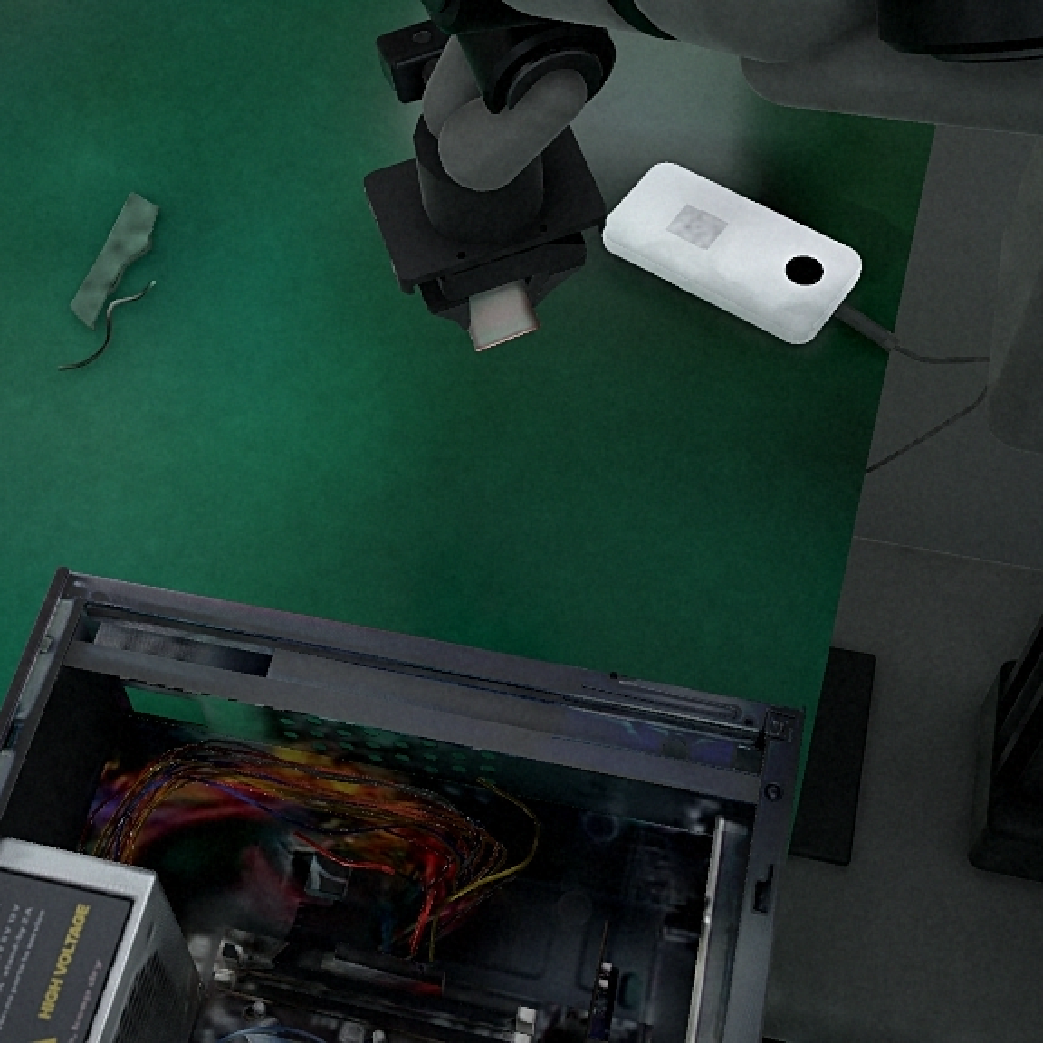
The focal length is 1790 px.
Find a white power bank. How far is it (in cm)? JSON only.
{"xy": [728, 234], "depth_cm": 110.4}
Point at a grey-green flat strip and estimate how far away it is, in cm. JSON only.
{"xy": [131, 232], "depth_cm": 117.0}
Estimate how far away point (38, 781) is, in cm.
85.4
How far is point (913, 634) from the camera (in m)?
1.580
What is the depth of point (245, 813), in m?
0.932
